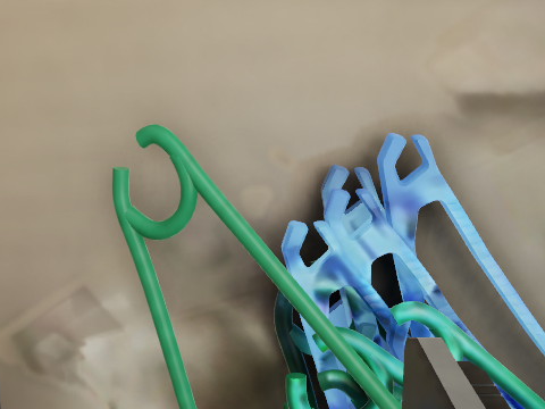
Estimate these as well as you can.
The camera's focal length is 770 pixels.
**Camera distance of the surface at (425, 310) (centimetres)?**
31.6 centimetres

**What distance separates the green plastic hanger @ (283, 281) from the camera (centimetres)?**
29.8 centimetres

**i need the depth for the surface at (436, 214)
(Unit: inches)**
13.7 inches

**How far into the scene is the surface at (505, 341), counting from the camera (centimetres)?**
36.3 centimetres

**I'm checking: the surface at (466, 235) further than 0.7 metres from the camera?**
no

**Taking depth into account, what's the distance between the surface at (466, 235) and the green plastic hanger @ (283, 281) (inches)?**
3.4 inches

